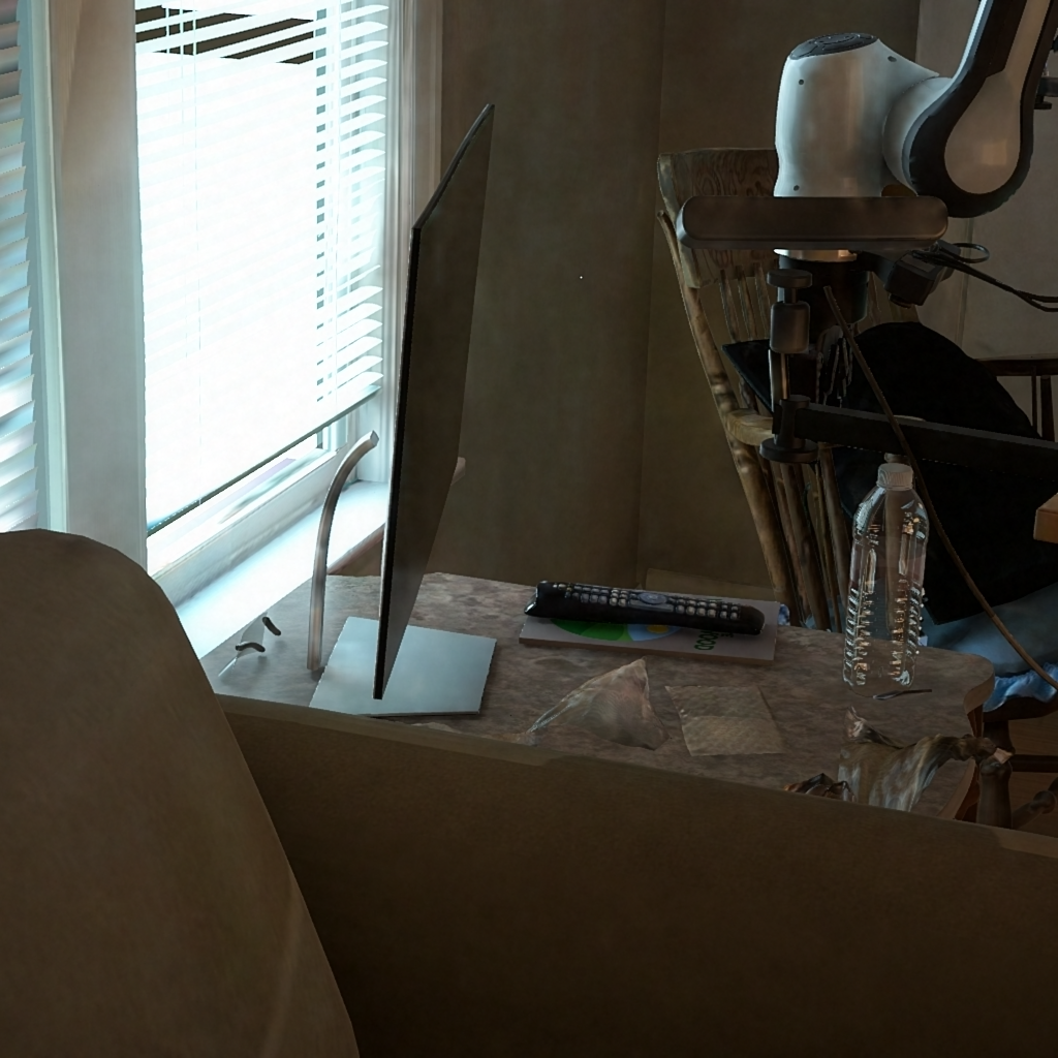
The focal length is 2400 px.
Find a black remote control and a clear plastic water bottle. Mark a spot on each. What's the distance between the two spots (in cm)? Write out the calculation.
Black remote control: pixel (576, 603), depth ≈ 219.1 cm
Clear plastic water bottle: pixel (891, 622), depth ≈ 203.7 cm
Offset across the image ≈ 26.4 cm
Depth offset = 219.1 - 203.7 = 15.4 cm
Total distance = √(offset across the image² + depth offset²) = √(26.4² + 15.4²) = 30.6 cm
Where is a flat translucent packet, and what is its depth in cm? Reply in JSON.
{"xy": [742, 720], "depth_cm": 198.6}
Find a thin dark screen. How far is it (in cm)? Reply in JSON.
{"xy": [365, 664], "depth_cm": 209.1}
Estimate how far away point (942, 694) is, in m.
2.085
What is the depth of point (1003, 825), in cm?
251.3
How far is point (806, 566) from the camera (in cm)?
257.2
